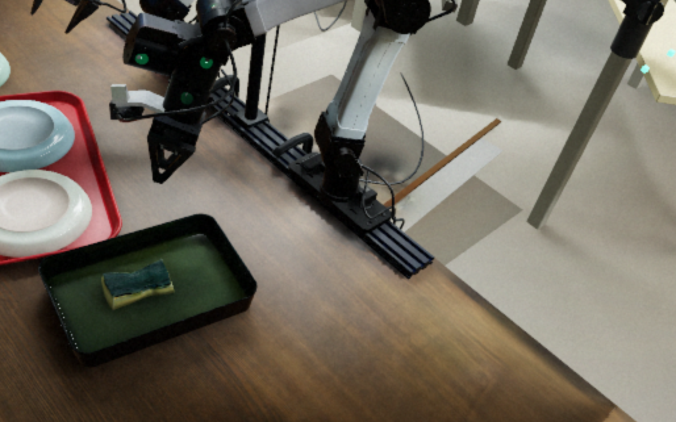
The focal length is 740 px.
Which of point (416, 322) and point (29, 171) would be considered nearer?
point (416, 322)

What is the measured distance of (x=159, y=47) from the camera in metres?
0.975

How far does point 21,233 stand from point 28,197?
0.078m

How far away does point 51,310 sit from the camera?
3.403 ft

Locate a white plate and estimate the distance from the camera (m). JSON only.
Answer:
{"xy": [20, 224], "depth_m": 1.111}

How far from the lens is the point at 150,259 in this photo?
111.8 cm

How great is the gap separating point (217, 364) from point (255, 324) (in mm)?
89

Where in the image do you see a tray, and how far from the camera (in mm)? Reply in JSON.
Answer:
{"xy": [190, 267], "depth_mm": 1118}

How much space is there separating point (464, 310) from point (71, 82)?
86.0 cm

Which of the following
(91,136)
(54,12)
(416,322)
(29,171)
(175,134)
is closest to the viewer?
(175,134)

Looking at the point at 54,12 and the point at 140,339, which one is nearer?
the point at 140,339

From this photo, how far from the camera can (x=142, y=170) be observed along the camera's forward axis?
1.275m

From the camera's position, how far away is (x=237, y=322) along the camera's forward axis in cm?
107.1

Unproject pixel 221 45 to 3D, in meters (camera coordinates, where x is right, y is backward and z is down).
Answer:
(-0.151, -0.965, -0.216)

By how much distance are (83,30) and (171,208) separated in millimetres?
567

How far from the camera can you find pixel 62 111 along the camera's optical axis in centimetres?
135.3

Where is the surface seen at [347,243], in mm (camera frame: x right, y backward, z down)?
(16, -1222, 55)

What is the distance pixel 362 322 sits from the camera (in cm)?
110.6

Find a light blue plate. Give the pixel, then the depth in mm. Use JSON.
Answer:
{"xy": [9, 147], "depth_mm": 1228}

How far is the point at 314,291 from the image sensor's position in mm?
1137
